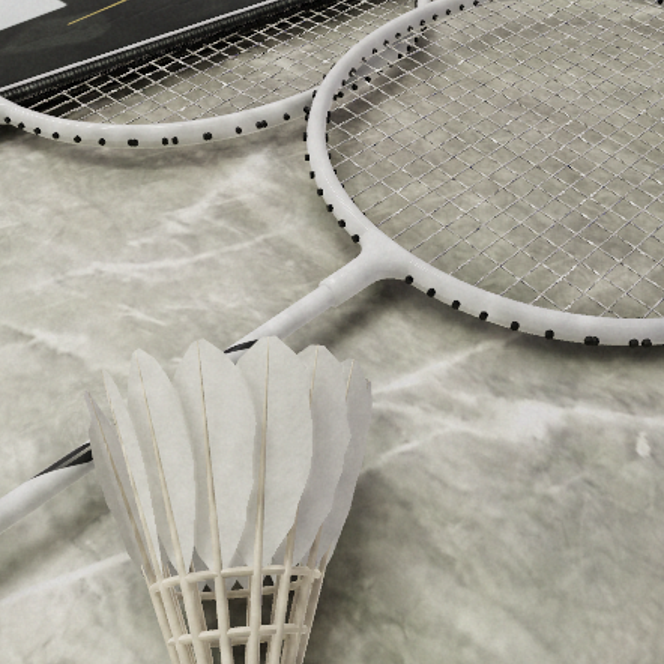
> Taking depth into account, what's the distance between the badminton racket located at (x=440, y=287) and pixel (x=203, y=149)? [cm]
12.8
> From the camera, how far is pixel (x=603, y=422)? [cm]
18.1
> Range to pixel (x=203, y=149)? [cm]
26.5
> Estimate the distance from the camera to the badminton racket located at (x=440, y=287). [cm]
19.6
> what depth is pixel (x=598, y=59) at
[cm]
31.3
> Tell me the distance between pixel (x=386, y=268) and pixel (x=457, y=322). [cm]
2.9
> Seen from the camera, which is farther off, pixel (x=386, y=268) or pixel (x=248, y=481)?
pixel (x=386, y=268)
